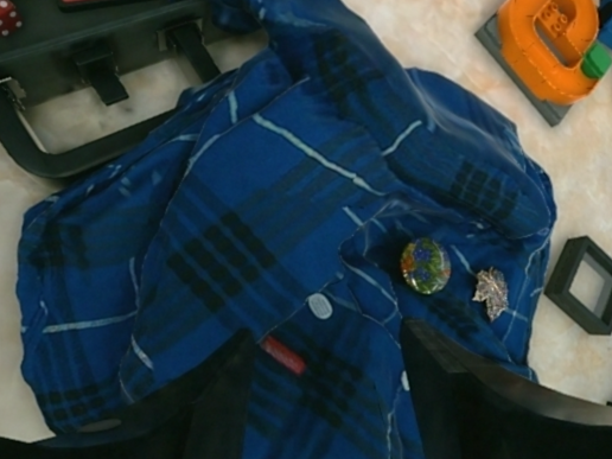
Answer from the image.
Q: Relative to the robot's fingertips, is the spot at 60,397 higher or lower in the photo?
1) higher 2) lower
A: 2
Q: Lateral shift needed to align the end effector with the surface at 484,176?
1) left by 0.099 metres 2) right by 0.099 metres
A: 2
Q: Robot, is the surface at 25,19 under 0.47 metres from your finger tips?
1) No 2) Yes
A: 2
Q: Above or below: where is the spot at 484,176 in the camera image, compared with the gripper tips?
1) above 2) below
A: 1
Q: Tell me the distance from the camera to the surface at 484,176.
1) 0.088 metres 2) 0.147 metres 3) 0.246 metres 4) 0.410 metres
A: 3
